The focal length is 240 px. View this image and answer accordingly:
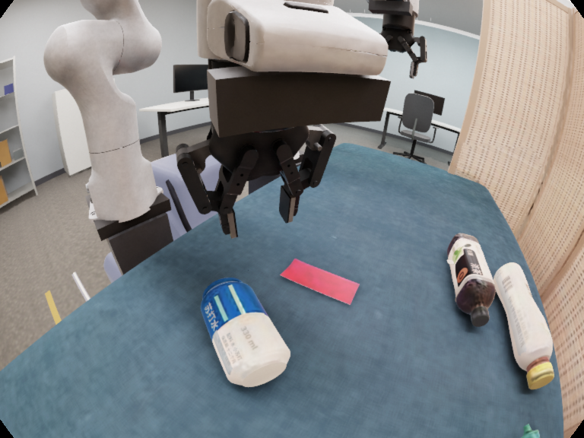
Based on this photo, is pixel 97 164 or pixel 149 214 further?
pixel 149 214

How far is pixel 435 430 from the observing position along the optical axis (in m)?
0.155

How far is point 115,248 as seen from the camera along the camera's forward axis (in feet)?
1.295

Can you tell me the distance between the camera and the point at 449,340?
25.6 centimetres

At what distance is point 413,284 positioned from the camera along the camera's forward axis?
0.349m

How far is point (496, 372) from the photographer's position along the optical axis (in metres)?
0.198

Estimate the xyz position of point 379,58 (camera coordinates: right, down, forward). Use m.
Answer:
(0.039, -0.071, 0.087)

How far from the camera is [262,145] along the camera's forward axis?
183 mm

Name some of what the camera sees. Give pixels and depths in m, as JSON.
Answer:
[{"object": "white bottle", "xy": [523, 313], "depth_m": 0.221}, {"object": "dark brown bottle", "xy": [464, 248], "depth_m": 0.345}, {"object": "red paper strip", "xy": [344, 291], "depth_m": 0.331}]

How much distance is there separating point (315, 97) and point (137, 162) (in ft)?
1.419

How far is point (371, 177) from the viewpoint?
28.94 inches

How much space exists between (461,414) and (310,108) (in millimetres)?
334

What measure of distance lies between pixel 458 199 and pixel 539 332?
57.9 centimetres

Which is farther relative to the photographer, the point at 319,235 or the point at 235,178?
the point at 319,235

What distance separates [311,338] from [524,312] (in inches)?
12.57

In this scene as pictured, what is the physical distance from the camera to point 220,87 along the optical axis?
7.9 cm

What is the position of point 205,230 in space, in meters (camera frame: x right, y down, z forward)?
(-0.161, 0.021, 0.435)

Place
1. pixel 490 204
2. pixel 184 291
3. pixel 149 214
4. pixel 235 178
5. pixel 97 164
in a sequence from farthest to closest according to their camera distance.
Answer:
pixel 490 204 > pixel 149 214 > pixel 97 164 > pixel 184 291 > pixel 235 178
